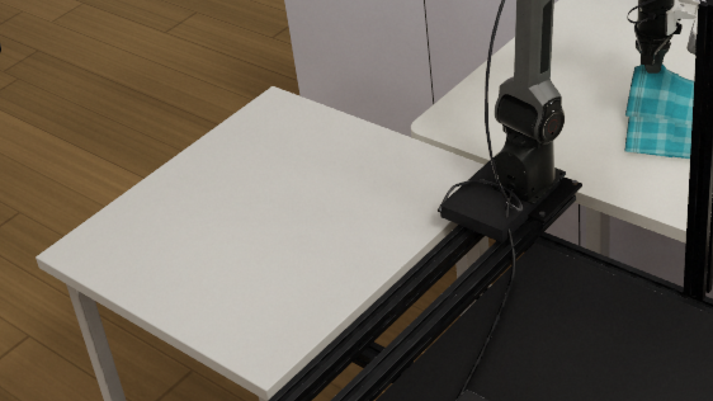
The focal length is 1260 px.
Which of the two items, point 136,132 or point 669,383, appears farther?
point 136,132

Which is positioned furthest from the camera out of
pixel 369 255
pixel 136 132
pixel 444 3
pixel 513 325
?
pixel 136 132

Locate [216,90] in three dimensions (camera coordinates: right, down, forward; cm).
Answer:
(-42.9, -33.6, 383.3)

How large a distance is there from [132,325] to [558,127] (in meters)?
1.453

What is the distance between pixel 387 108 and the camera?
3205mm

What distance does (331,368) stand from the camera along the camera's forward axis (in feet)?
5.876

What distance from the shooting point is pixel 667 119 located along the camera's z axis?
2.160 metres

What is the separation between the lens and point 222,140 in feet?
7.552

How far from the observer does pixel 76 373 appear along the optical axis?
2931mm

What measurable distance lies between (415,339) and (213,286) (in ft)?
1.183

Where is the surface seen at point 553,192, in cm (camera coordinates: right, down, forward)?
(31.2, -1.4, 202.3)

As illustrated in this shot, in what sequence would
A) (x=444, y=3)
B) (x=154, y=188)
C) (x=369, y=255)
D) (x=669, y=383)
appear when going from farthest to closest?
(x=444, y=3) → (x=154, y=188) → (x=369, y=255) → (x=669, y=383)

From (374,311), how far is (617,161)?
0.525 metres

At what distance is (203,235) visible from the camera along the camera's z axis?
82.24 inches

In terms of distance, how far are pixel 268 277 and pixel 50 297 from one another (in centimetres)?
133.3

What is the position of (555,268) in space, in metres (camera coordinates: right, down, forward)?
(0.299, 0.102, 1.931)

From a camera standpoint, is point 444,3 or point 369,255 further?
point 444,3

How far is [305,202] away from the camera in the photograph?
83.83 inches

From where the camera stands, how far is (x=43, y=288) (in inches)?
125.37

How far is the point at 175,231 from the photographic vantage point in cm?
210.5

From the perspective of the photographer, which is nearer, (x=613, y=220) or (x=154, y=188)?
(x=154, y=188)

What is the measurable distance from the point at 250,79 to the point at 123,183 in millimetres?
583

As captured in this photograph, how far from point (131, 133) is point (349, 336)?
2.015 metres
